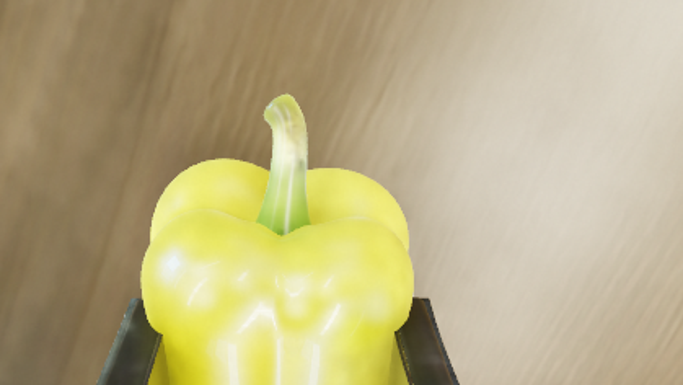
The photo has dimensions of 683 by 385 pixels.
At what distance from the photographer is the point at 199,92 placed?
0.201 metres

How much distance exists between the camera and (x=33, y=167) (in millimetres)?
205

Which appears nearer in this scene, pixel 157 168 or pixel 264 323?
pixel 264 323

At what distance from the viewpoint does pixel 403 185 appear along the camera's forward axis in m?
0.210

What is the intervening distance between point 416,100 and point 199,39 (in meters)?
0.052

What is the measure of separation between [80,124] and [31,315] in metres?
0.052

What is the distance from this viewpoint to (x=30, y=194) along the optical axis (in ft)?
0.678

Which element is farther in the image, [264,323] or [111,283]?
[111,283]

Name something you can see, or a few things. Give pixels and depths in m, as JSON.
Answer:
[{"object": "yellow bell pepper", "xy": [294, 343], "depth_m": 0.128}]

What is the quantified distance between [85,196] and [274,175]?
0.086m

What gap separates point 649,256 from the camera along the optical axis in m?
0.218

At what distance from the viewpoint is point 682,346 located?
0.226 metres

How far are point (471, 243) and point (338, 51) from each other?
58 mm

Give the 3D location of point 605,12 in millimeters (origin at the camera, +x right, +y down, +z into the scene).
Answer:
(59, -41, 200)

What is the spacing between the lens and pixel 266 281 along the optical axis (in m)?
0.126

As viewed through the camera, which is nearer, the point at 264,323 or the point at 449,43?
the point at 264,323

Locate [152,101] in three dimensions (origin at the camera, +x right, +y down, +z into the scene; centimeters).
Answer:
(-4.4, -2.1, 20.1)

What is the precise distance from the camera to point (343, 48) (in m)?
0.200
